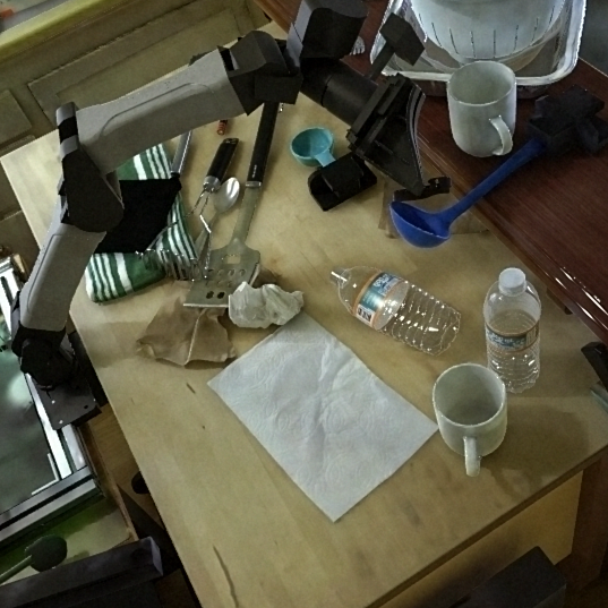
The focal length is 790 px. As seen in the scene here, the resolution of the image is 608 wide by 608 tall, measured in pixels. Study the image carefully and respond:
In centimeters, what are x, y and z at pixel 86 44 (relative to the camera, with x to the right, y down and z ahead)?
(-50.3, -60.1, 186.3)

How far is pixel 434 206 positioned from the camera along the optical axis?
3.878ft

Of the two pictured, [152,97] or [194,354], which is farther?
[194,354]

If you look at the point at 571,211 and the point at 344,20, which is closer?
the point at 344,20

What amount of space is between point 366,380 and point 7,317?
62.4 cm

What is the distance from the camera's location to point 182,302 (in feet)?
3.851

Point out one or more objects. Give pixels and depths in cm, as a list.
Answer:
- white mug (484, 101): 101.3 cm
- white paper towel (337, 413): 101.4 cm
- crumpled brown paper (187, 332): 113.5 cm
- kitchen utensil (221, 169): 130.5 cm

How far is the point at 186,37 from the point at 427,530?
1.459 meters

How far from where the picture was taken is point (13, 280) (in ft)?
4.424

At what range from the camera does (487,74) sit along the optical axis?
0.977 metres

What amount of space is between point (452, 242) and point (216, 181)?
40.2 cm

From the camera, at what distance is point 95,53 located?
187.0cm

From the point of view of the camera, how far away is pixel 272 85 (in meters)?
0.880

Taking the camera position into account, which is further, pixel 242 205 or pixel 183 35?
pixel 183 35

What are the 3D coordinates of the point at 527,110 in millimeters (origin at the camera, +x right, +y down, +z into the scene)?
(297, -258, 1040)

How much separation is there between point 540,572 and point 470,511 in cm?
39.3

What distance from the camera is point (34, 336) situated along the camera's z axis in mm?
1100

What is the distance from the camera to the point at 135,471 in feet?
6.902
